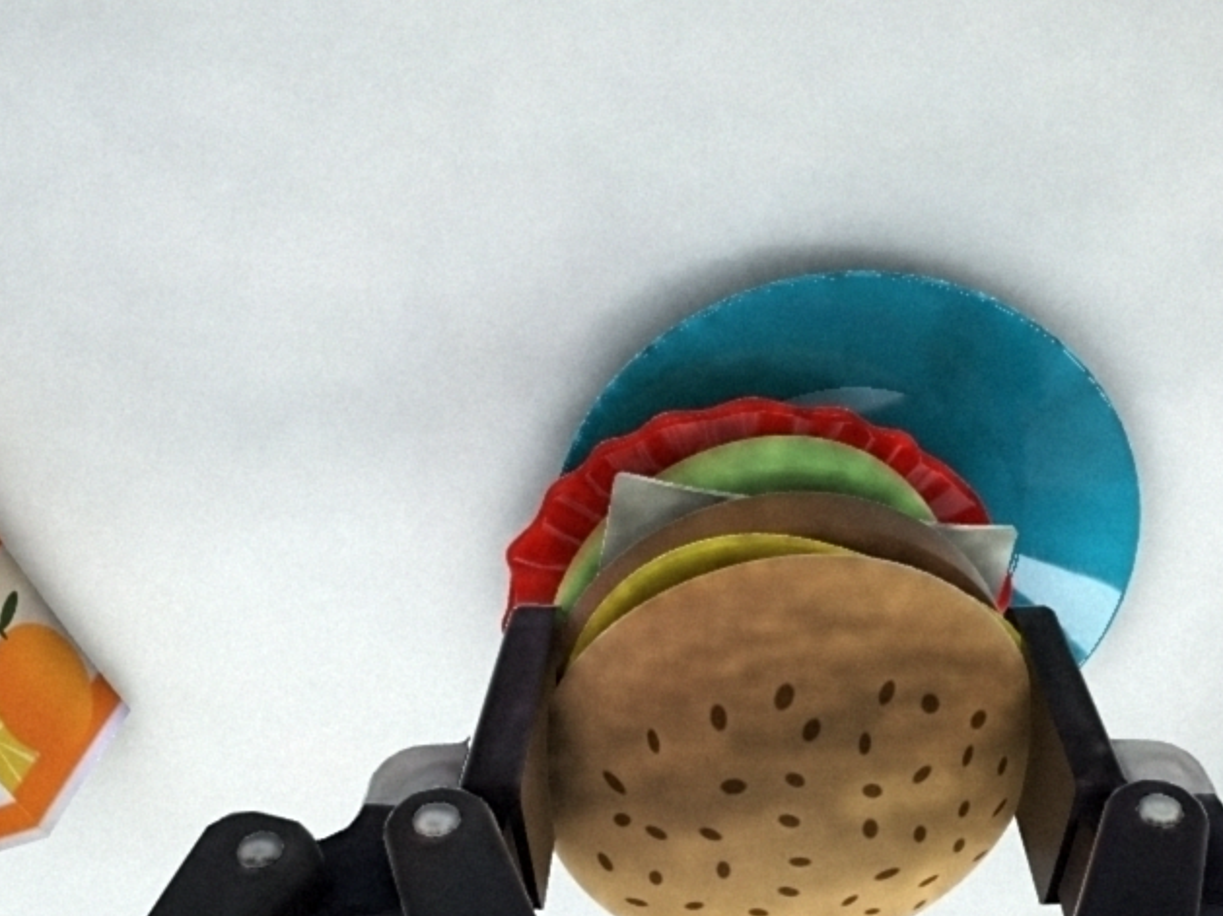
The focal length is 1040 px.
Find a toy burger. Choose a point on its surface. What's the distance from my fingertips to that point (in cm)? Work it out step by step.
Where the fingertips would meet: pixel (782, 638), depth ≈ 14.9 cm
Toy burger: pixel (726, 611), depth ≈ 11.6 cm
Forward = object depth − fingertip depth = 11.6 − 14.9 = -3.3 cm
Right of the fingertips ≈ -0.8 cm
Down from the fingertips ≈ -0.8 cm
Distance = √(forward² + right² + down²) = √((-3.3)² + (-0.8)² + (-0.8)²) = 3.5 cm
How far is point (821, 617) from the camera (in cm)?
11.4
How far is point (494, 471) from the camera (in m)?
0.172
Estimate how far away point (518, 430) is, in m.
0.168
